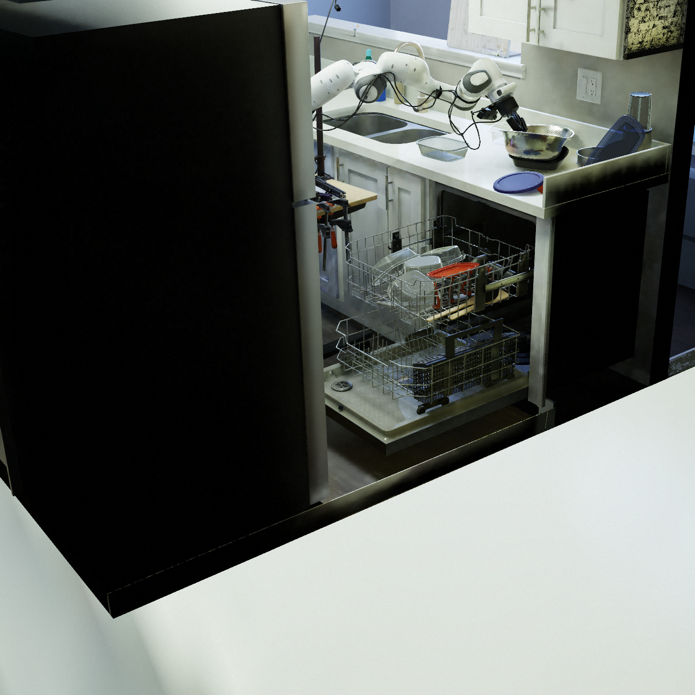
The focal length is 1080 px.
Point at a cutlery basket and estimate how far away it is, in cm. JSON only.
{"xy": [497, 337], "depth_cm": 402.2}
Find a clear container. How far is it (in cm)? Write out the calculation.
Position in the image: (445, 144)
Edges: (416, 143), (466, 153)
Size in the image = sqrt((466 - 416)^2 + (153 - 143)^2) = 51 px
Physical size ≈ 20.9 cm
Depth = focal length * physical size / size in the image = 1080 * 20.9 / 51 = 442.6 cm
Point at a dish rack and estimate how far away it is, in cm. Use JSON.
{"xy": [412, 336], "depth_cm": 445.8}
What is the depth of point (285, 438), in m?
3.483
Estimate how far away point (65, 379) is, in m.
3.095
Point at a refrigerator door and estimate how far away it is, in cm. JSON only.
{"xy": [291, 40], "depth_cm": 300.0}
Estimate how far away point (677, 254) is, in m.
4.294
